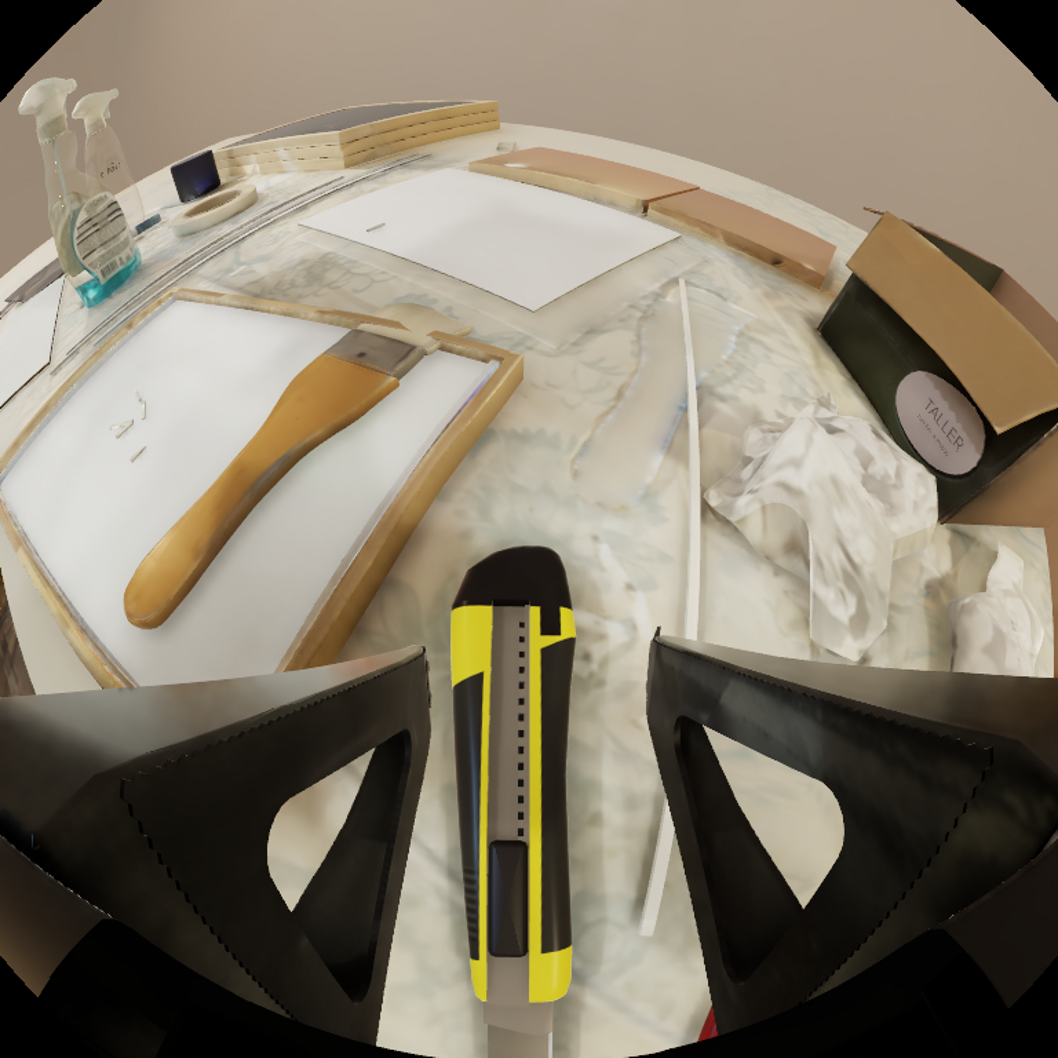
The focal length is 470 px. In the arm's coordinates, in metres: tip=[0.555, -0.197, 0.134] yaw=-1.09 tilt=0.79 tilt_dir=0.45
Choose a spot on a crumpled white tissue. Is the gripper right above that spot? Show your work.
Crumpled white tissue: pixel (806, 467)
Where the gripper would land: (531, 709)
Error right in the image ≈ 0.088 m
Error up in the image ≈ 0.066 m
Image right, in the arm's axes = (cos(yaw), sin(yaw)) = (cos(-1.09), sin(-1.09)) = (0.462, -0.887)
Image up, in the arm's axes = (-sin(yaw), cos(yaw)) = (0.887, 0.462)
Move = error right · image right + error up · image up = 0.088 · (0.462, -0.887) + 0.066 · (0.887, 0.462) = (0.099, -0.048) m
New position = tip + move = (0.555, -0.197) + (0.099, -0.048) = (0.654, -0.245) m
Length of the move = √(0.099² + (-0.048)²) = 0.110 m
Lined up (within 0.02 m)? 0.110 ≥ 0.02, so no
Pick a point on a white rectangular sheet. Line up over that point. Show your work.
White rectangular sheet: pixel (544, 254)
Where the gripper would land: (531, 709)
Error right in the image ≈ 0.011 m
Error up in the image ≈ 0.293 m
Image right, in the arm's axes = (cos(yaw), sin(yaw)) = (cos(-1.09), sin(-1.09)) = (0.462, -0.887)
Image up, in the arm's axes = (-sin(yaw), cos(yaw)) = (0.887, 0.462)
Move = error right · image right + error up · image up = 0.011 · (0.462, -0.887) + 0.293 · (0.887, 0.462) = (0.265, 0.126) m
New position = tip + move = (0.555, -0.197) + (0.265, 0.126) = (0.820, -0.071) m
Length of the move = √(0.265² + 0.126²) = 0.293 m
Lined up already (within 0.02 m)? 0.293 ≥ 0.02, so no
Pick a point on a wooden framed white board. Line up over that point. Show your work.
Wooden framed white board: pixel (365, 583)
Where the gripper would land: (531, 709)
Error right in the image ≈ -0.054 m
Error up in the image ≈ 0.039 m
Image right, in the arm's axes = (cos(yaw), sin(yaw)) = (cos(-1.09), sin(-1.09)) = (0.462, -0.887)
Image up, in the arm's axes = (-sin(yaw), cos(yaw)) = (0.887, 0.462)
Move = error right · image right + error up · image up = -0.054 · (0.462, -0.887) + 0.039 · (0.887, 0.462) = (0.010, 0.066) m
New position = tip + move = (0.555, -0.197) + (0.010, 0.066) = (0.565, -0.131) m
Length of the move = √(0.010² + 0.066²) = 0.067 m
Lined up already (within 0.02 m)? 0.067 ≥ 0.02, so no
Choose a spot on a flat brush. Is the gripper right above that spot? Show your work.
Flat brush: pixel (361, 362)
Where the gripper would land: (531, 709)
Error right in the image ≈ -0.077 m
Error up in the image ≈ 0.146 m
Image right, in the arm's axes = (cos(yaw), sin(yaw)) = (cos(-1.09), sin(-1.09)) = (0.462, -0.887)
Image up, in the arm's axes = (-sin(yaw), cos(yaw)) = (0.887, 0.462)
Move = error right · image right + error up · image up = -0.077 · (0.462, -0.887) + 0.146 · (0.887, 0.462) = (0.094, 0.136) m
New position = tip + move = (0.555, -0.197) + (0.094, 0.136) = (0.649, -0.061) m
Length of the move = √(0.094² + 0.136²) = 0.165 m
Lined up (within 0.02 m)? 0.165 ≥ 0.02, so no
